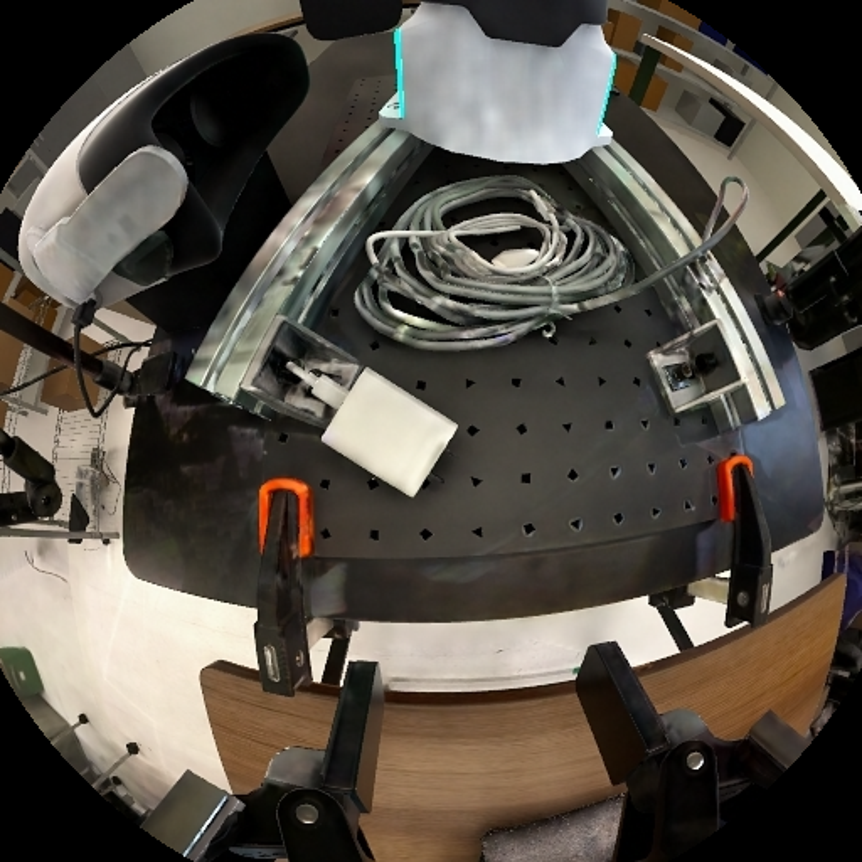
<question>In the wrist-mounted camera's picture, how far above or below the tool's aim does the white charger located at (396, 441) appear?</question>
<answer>up 4.6cm</answer>
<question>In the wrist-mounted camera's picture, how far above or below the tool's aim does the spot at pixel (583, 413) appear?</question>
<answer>up 5.4cm</answer>
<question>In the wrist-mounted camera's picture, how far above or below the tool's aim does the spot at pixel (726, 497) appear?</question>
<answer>up 1.0cm</answer>
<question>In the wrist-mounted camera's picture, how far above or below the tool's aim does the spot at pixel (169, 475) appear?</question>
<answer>up 1.3cm</answer>
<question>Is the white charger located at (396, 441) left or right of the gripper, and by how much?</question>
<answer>left 2.9cm</answer>
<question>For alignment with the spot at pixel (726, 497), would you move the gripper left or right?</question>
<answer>right</answer>
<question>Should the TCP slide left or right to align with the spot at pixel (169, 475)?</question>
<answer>left</answer>
